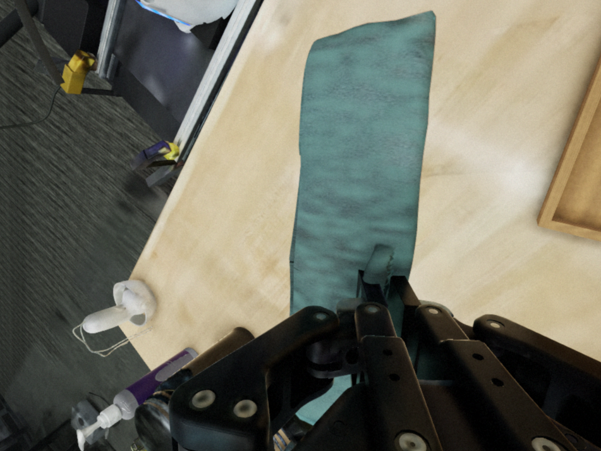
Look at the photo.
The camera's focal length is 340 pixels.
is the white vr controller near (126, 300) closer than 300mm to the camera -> No
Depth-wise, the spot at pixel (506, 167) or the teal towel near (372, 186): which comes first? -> Comparing the spot at pixel (506, 167) and the teal towel near (372, 186), the smaller distance from the camera belongs to the teal towel near (372, 186).
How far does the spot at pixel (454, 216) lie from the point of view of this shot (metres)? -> The spot at pixel (454, 216) is at a depth of 0.372m.
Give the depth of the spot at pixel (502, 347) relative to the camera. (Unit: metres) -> The spot at pixel (502, 347) sits 0.106m from the camera.
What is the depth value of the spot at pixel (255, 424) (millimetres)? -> The range from the camera to the spot at pixel (255, 424) is 72mm.
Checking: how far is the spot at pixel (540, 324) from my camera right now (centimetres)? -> Along the camera's viewing axis, the spot at pixel (540, 324) is 35.3cm out.
